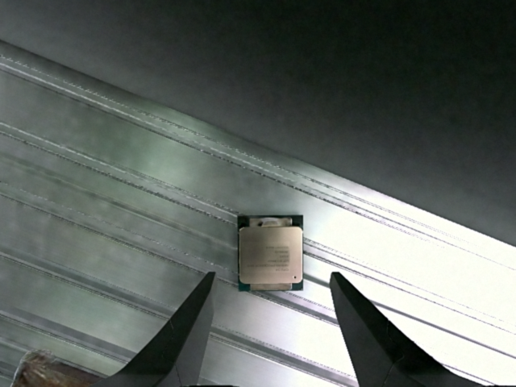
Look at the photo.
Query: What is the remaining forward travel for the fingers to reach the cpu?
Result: Approximately 0.023 m.
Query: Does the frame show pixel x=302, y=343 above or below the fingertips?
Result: Below.
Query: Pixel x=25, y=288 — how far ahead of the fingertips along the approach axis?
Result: Approximately 0.021 m.
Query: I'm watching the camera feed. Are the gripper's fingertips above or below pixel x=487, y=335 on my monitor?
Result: Above.
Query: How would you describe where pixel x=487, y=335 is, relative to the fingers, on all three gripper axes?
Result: 0.155 m to the right; 0.066 m down; 0.009 m forward.
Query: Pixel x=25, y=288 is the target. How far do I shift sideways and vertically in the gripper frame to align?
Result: 0.169 m to the left; 0.032 m down.
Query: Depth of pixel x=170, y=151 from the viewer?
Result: Approximately 0.158 m.
